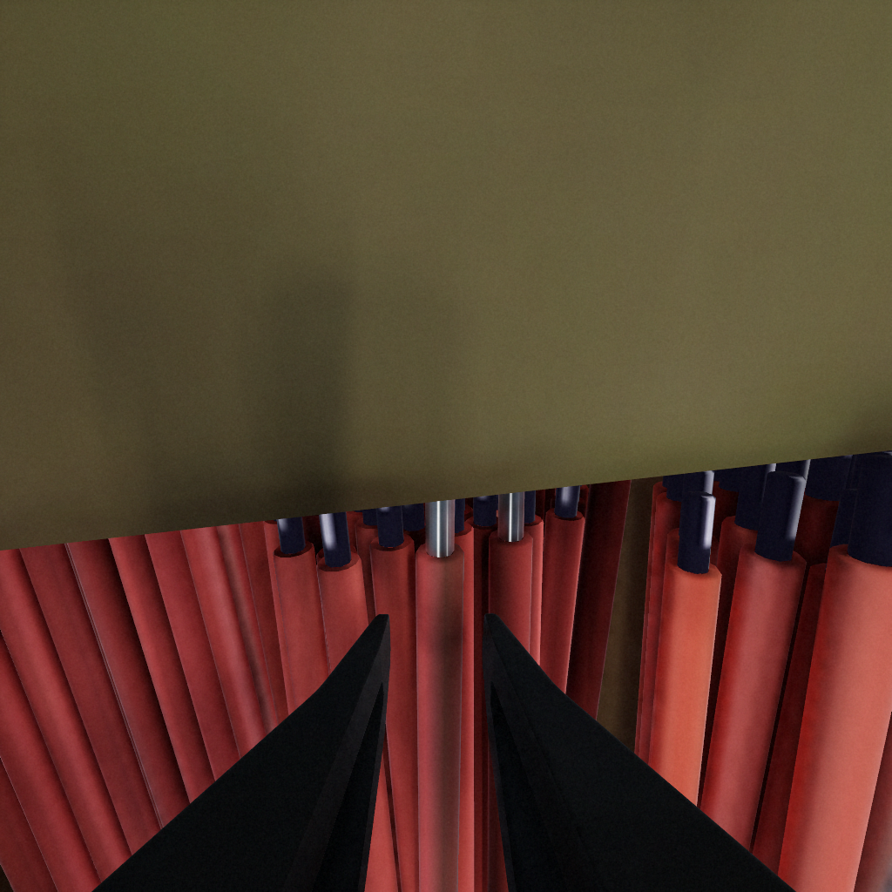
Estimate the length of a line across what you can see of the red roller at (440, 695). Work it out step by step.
Actual size ≈ 1.3 cm
Opposite edges: (417, 695), (461, 695)
Size in pixels = 461 - 417 = 44 px
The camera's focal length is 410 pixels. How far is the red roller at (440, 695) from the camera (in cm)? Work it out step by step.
Depth = focal length * actual size / size in pixels = 410 * 1.3 / 44 = 12.1 cm
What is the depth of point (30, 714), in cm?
17.7
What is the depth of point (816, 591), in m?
0.098
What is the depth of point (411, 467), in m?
0.062
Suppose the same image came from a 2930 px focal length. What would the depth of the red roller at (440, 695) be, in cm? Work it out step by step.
Depth = focal length * actual size / size in pixels = 2930 * 1.3 / 44 = 86.6 cm
